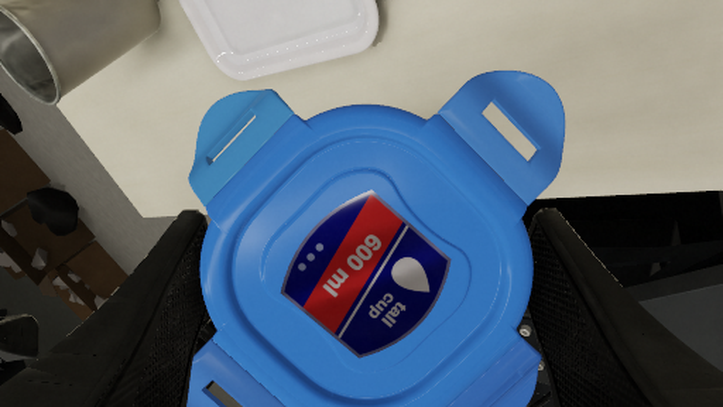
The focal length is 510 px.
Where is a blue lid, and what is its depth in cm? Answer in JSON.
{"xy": [300, 256], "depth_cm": 13.4}
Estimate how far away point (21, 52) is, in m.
0.455
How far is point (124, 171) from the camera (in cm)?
75.1
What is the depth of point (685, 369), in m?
0.092
